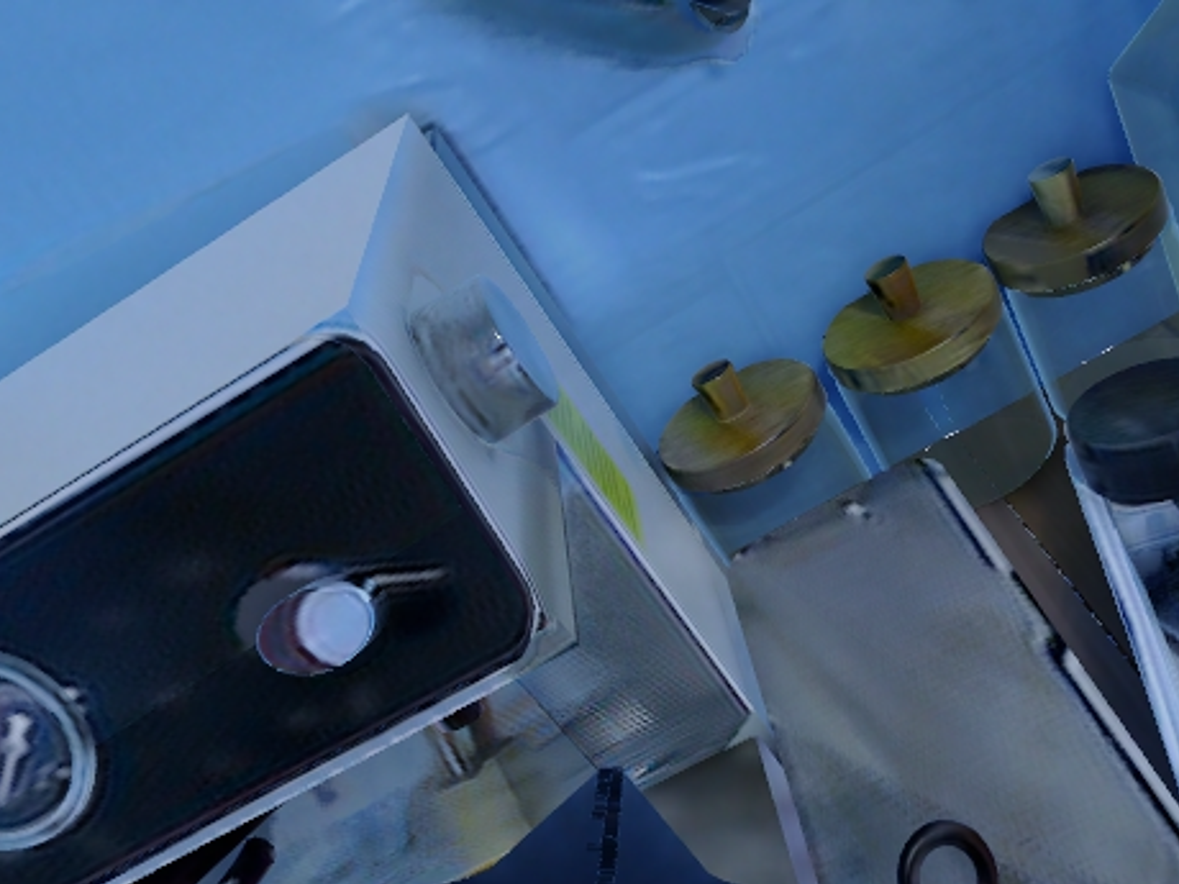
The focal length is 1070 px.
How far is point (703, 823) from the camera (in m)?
0.441
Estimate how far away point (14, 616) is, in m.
0.268
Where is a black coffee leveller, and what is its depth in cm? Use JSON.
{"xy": [1113, 431], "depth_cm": 43.5}
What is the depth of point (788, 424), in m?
0.527
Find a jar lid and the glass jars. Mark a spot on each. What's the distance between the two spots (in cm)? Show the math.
Jar lid: pixel (959, 301), depth ≈ 52.5 cm
Glass jars: pixel (993, 393), depth ≈ 53.2 cm
Gap across the image ≈ 4.8 cm
Depth gap = 53.2 - 52.5 = 0.7 cm
Total distance = sqrt(gap across the image^2 + depth gap^2) = sqrt(4.8^2 + 0.7^2) = 4.9 cm
